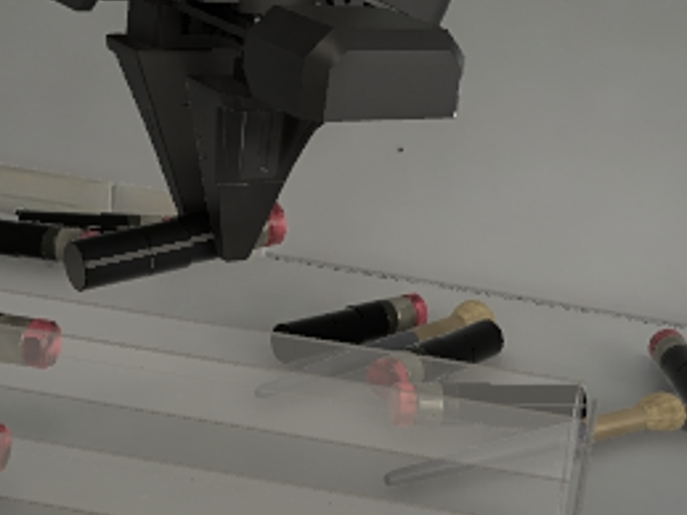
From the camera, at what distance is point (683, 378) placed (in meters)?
0.669

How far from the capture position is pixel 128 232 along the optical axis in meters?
0.541

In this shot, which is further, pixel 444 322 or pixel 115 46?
pixel 444 322

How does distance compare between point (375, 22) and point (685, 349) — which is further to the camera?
point (685, 349)

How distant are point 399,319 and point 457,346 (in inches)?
1.79

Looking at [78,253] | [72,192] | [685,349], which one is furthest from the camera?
[72,192]

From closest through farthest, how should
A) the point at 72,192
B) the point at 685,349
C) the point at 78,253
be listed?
the point at 78,253, the point at 685,349, the point at 72,192

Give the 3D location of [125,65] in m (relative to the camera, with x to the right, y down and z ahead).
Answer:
(-0.077, -0.068, 0.553)

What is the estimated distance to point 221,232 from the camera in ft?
1.783

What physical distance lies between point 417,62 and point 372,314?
248mm

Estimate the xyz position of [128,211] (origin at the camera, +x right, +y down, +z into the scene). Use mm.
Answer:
(-115, -25, 836)

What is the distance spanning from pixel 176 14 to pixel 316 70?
0.363 feet

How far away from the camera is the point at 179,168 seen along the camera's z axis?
0.559 meters

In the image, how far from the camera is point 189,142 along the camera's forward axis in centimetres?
56.0

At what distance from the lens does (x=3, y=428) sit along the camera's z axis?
51.9 cm

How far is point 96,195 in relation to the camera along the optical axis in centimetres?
83.9

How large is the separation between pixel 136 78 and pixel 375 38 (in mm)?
119

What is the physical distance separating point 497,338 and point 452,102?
0.234 metres

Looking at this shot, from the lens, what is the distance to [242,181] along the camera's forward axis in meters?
0.534

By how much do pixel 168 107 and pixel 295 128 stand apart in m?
0.050

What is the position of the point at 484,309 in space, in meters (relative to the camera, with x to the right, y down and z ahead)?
(0.068, 0.025, 0.739)

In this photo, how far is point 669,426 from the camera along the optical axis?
0.644 metres
